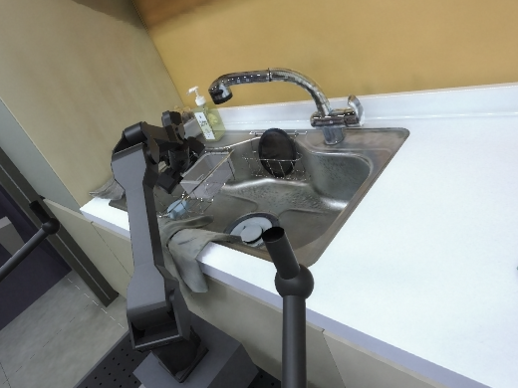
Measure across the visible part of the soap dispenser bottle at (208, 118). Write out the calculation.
Physical span ~ 20.5 cm
Edges: (194, 87), (218, 140)
Span in the image = sqrt((218 - 194)**2 + (140 - 87)**2) = 58 px
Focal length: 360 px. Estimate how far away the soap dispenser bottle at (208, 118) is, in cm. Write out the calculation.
Depth = focal length * physical span / span in the image = 360 * 20.5 / 58 = 127.2 cm
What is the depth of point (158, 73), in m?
1.475
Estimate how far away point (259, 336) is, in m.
0.859
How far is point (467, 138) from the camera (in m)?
0.746
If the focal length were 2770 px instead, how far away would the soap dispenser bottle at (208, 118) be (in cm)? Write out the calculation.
Depth = focal length * physical span / span in the image = 2770 * 20.5 / 58 = 979.1 cm
